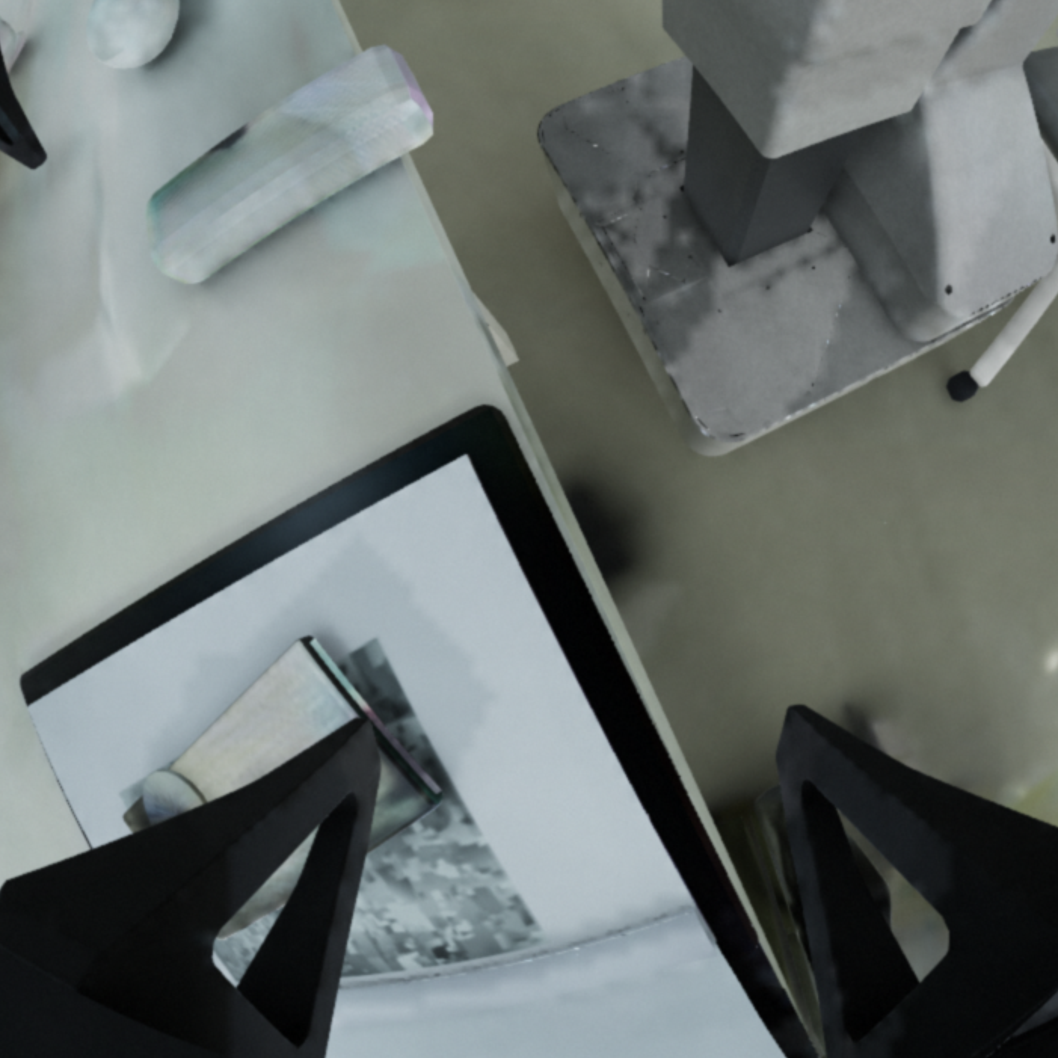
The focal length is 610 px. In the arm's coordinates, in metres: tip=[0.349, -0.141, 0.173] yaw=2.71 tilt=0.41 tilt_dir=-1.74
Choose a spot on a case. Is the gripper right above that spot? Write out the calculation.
Case: at (234, 187)
Going straight down, the gripper lands at: (607, 644)
Gap right in the image: about -0.135 m
Gap up in the image: about 0.165 m
Image right, in the arm's axes = (cos(yaw), sin(yaw)) = (cos(2.71), sin(2.71)) = (-0.908, 0.418)
Image up, in the arm's axes = (-sin(yaw), cos(yaw)) = (-0.418, -0.908)
Move = gap right * image right + gap up * image up = -0.135 * (-0.908, 0.418) + 0.165 * (-0.418, -0.908) = (0.054, -0.206) m
Goal = tip + move = (0.349, -0.141) + (0.054, -0.206) = (0.403, -0.347) m
Distance to move = sqrt(0.054^2 + (-0.206)^2) = 0.213 m
Lined up (within 0.02 m)? 0.213 >= 0.02, so no
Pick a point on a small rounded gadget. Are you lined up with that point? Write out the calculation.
Small rounded gadget: at (142, 2)
Going straight down, the gripper lands at: (607, 644)
Gap right in the image: about -0.236 m
Gap up in the image: about 0.313 m
Image right, in the arm's axes = (cos(yaw), sin(yaw)) = (cos(2.71), sin(2.71)) = (-0.908, 0.418)
Image up, in the arm's axes = (-sin(yaw), cos(yaw)) = (-0.418, -0.908)
Move = gap right * image right + gap up * image up = -0.236 * (-0.908, 0.418) + 0.313 * (-0.418, -0.908) = (0.083, -0.383) m
Goal = tip + move = (0.349, -0.141) + (0.083, -0.383) = (0.432, -0.524) m
Distance to move = sqrt(0.083^2 + (-0.383)^2) = 0.392 m
Lined up (within 0.02 m)? 0.392 >= 0.02, so no
